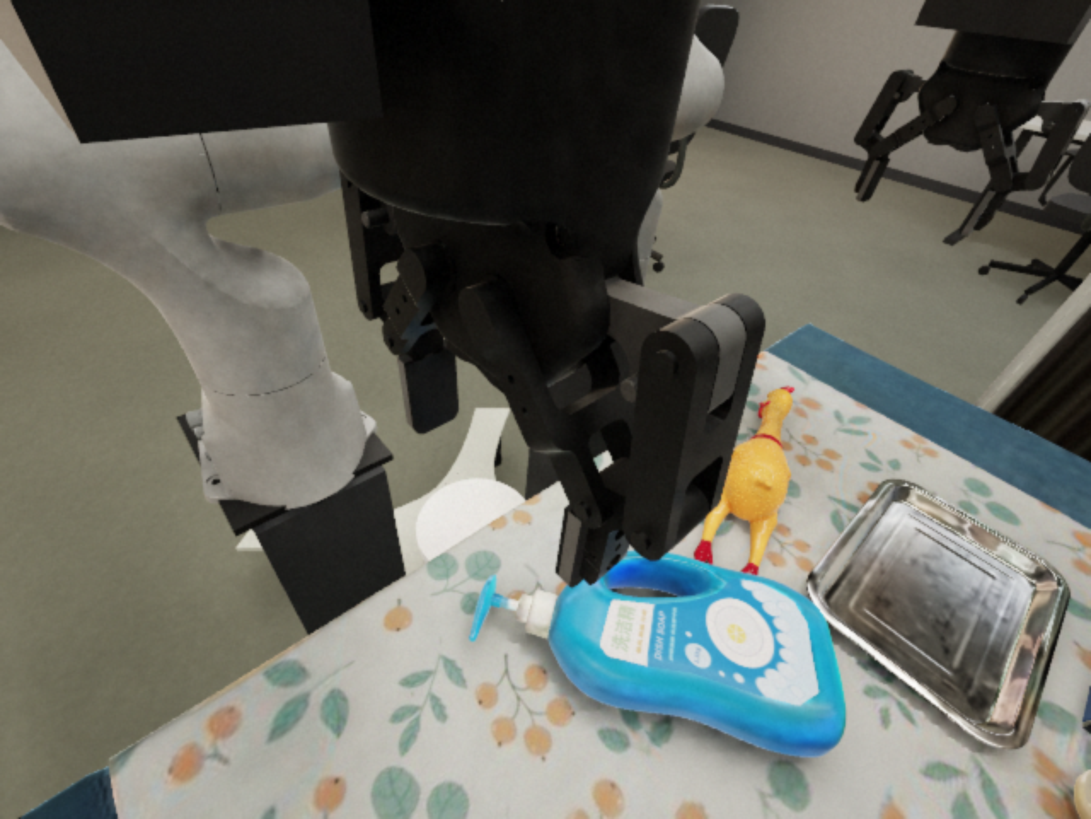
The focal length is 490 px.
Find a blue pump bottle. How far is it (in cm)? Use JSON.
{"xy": [704, 652], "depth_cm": 37.8}
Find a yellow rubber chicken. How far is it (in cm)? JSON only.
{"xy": [742, 497], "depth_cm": 52.7}
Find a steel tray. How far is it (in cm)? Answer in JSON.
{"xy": [1001, 666], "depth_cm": 45.1}
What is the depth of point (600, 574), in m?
0.150
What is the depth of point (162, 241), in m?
0.324
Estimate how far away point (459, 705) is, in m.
0.391
